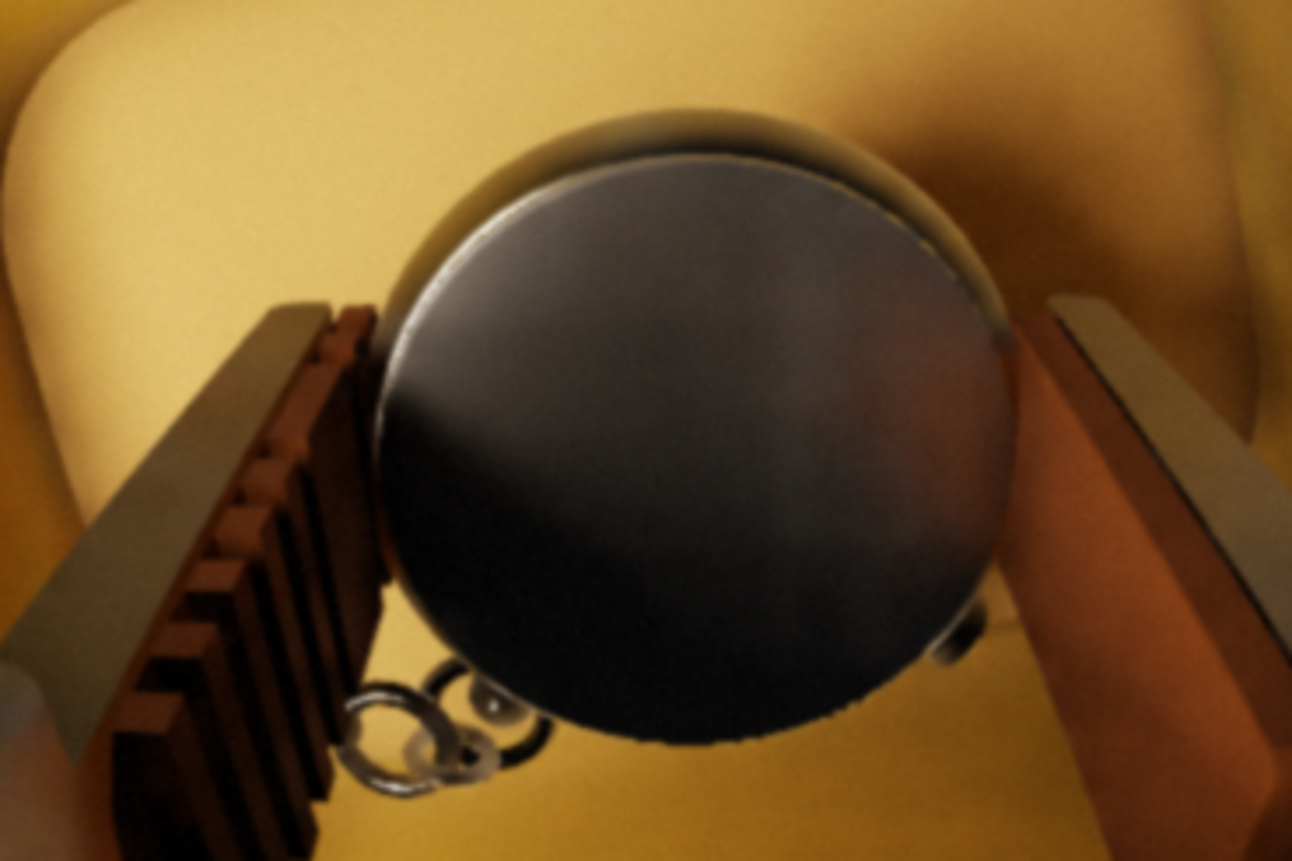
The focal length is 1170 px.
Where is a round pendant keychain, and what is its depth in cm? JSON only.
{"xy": [691, 460], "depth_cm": 6.4}
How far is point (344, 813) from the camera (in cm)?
13.3
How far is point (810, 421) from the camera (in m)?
0.063
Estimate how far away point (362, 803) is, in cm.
13.4
